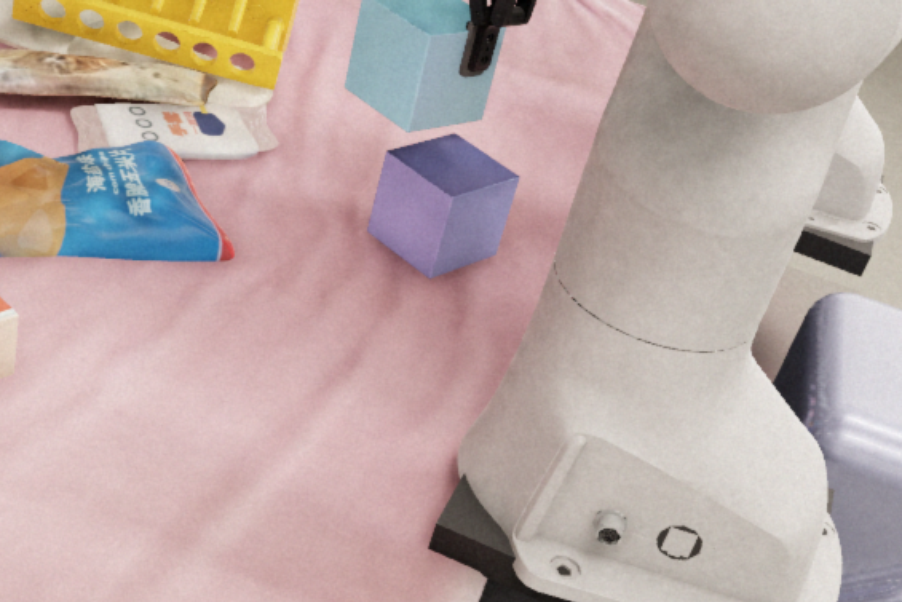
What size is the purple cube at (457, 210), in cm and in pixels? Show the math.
Physical span ~ 9.5 cm
Opposite edges: (378, 186), (504, 225)
Apparent span = sqrt((504 - 378)**2 + (225 - 186)**2) = 132 px
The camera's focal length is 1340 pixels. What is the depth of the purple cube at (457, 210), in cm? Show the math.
Distance = focal length * physical span / apparent span = 1340 * 9.5 / 132 = 96.4 cm
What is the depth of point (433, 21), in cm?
87.7
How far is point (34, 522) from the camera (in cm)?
67.1
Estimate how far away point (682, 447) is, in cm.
66.9
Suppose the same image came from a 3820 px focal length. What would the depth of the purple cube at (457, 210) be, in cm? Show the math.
Distance = focal length * physical span / apparent span = 3820 * 9.5 / 132 = 274.9 cm
